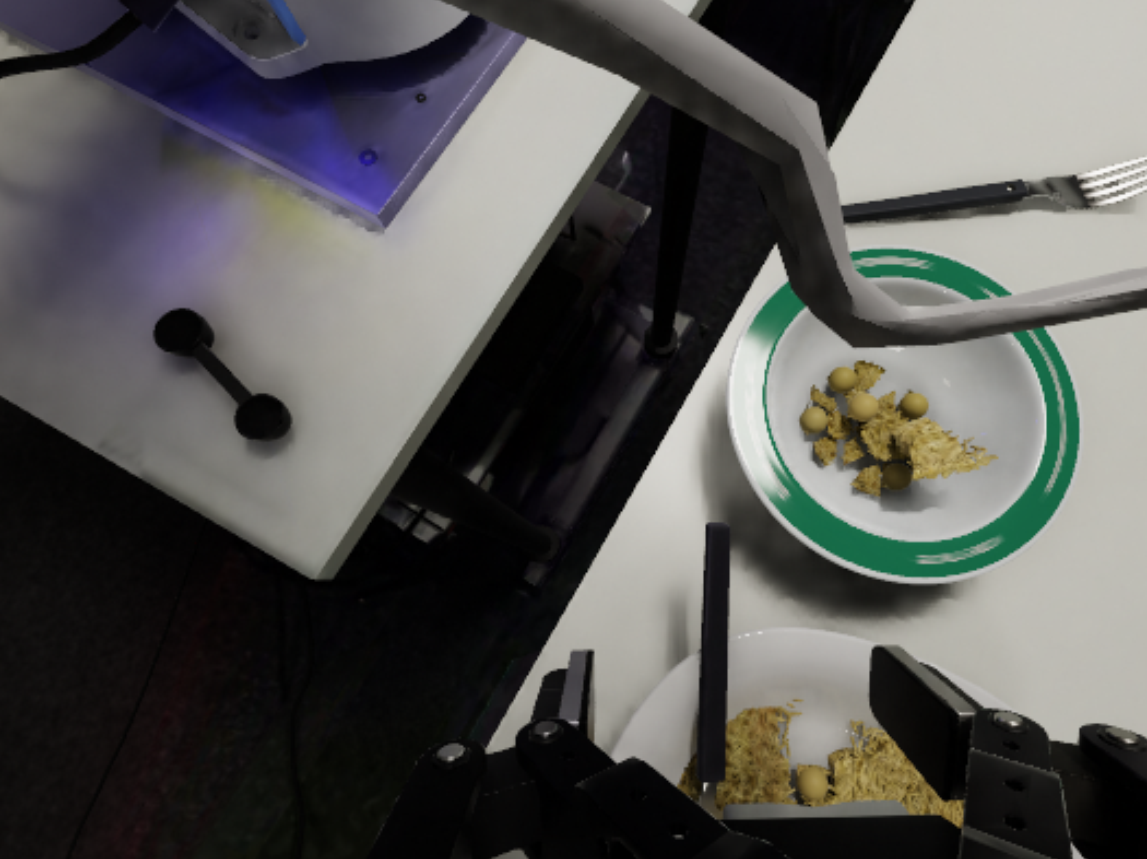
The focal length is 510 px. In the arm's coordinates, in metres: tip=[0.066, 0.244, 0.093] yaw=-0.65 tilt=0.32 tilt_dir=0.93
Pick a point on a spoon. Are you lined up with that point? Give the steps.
Spoon: at (711, 676)
Spot straight below the gripper: (687, 634)
Error right in the picture: about 0.004 m
Error up in the picture: about -0.013 m
Picture right, in the arm's axes = (cos(yaw), sin(yaw)) = (cos(-0.65), sin(-0.65)) = (0.796, -0.605)
Picture up, in the arm's axes = (-sin(yaw), cos(yaw)) = (0.605, 0.796)
Move = error right * picture right + error up * picture up = 0.004 * (0.796, -0.605) + (-0.013) * (0.605, 0.796) = (-0.005, -0.013) m
Goal = tip + move = (0.066, 0.244) + (-0.005, -0.013) = (0.061, 0.231) m
Distance to move = sqrt((-0.005)^2 + (-0.013)^2) = 0.014 m
Lined up (within 0.02 m)? 0.014 < 0.02, so yes
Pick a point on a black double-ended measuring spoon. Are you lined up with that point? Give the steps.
Black double-ended measuring spoon: at (191, 326)
Spot straight below the gripper: (687, 634)
Error right in the picture: about -0.256 m
Error up in the picture: about 0.160 m
Picture right, in the arm's axes = (cos(yaw), sin(yaw)) = (cos(-0.65), sin(-0.65)) = (0.796, -0.605)
Picture up, in the arm's axes = (-sin(yaw), cos(yaw)) = (0.605, 0.796)
Move = error right * picture right + error up * picture up = -0.256 * (0.796, -0.605) + 0.160 * (0.605, 0.796) = (-0.107, 0.282) m
Goal = tip + move = (0.066, 0.244) + (-0.107, 0.282) = (-0.041, 0.526) m
Distance to move = sqrt((-0.107)^2 + 0.282^2) = 0.302 m
Lined up (within 0.02 m)? 0.302 >= 0.02, so no
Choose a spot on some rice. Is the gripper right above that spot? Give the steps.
Rice: at (752, 772)
Spot straight below the gripper: (687, 634)
Error right in the picture: about 0.027 m
Error up in the picture: about -0.061 m
Picture right, in the arm's axes = (cos(yaw), sin(yaw)) = (cos(-0.65), sin(-0.65)) = (0.796, -0.605)
Picture up, in the arm's axes = (-sin(yaw), cos(yaw)) = (0.605, 0.796)
Move = error right * picture right + error up * picture up = 0.027 * (0.796, -0.605) + (-0.061) * (0.605, 0.796) = (-0.015, -0.065) m
Goal = tip + move = (0.066, 0.244) + (-0.015, -0.065) = (0.051, 0.179) m
Distance to move = sqrt((-0.015)^2 + (-0.065)^2) = 0.067 m
Lined up (within 0.02 m)? 0.067 >= 0.02, so no
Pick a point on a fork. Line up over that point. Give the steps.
Fork: at (995, 195)
Spot straight below the gripper: (687, 634)
Error right in the picture: about 0.190 m
Error up in the picture: about 0.249 m
Picture right, in the arm's axes = (cos(yaw), sin(yaw)) = (cos(-0.65), sin(-0.65)) = (0.796, -0.605)
Picture up, in the arm's axes = (-sin(yaw), cos(yaw)) = (0.605, 0.796)
Move = error right * picture right + error up * picture up = 0.190 * (0.796, -0.605) + 0.249 * (0.605, 0.796) = (0.302, 0.083) m
Goal = tip + move = (0.066, 0.244) + (0.302, 0.083) = (0.368, 0.327) m
Distance to move = sqrt(0.302^2 + 0.083^2) = 0.313 m
Lined up before moving (within 0.02 m)? 0.313 >= 0.02, so no
